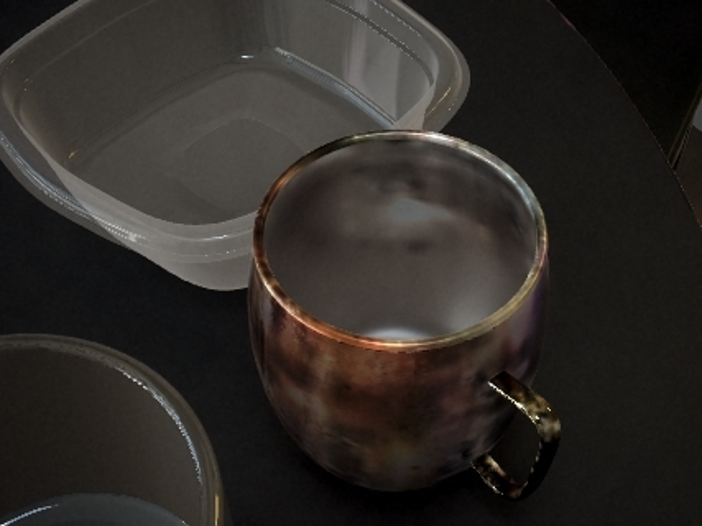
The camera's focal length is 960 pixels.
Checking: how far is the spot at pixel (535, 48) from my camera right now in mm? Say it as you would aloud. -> five hundred millimetres
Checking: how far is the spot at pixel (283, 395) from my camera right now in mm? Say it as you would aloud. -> two hundred ninety-four millimetres
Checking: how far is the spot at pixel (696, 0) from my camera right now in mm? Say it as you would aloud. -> one thousand eighty millimetres
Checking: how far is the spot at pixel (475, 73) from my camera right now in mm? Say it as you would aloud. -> four hundred eighty-eight millimetres
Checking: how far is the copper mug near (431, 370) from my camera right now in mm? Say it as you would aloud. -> two hundred sixty-four millimetres
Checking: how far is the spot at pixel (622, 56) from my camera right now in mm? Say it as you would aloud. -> one thousand fourteen millimetres
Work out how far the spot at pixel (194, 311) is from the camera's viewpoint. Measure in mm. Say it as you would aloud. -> three hundred ninety-three millimetres
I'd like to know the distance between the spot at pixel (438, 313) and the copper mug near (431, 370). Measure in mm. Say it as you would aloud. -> one hundred ten millimetres
